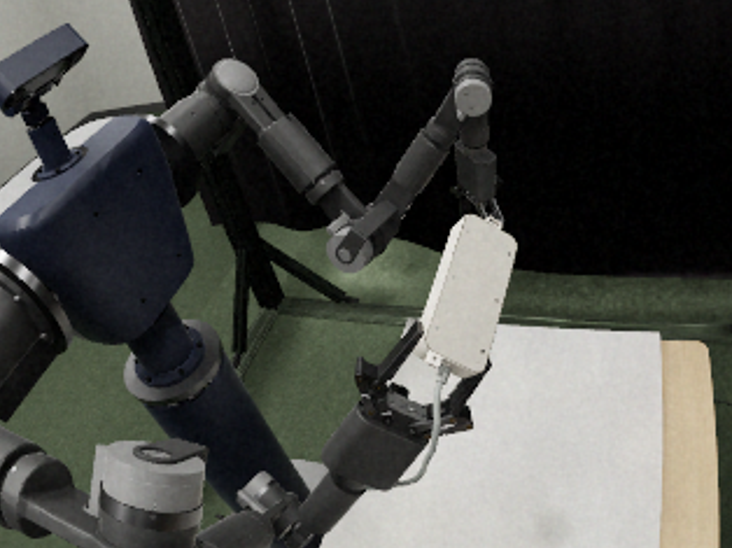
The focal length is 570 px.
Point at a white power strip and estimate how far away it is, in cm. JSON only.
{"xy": [455, 334], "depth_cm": 52.4}
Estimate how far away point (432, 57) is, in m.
1.747
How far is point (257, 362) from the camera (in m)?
1.988
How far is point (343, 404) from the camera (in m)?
1.766
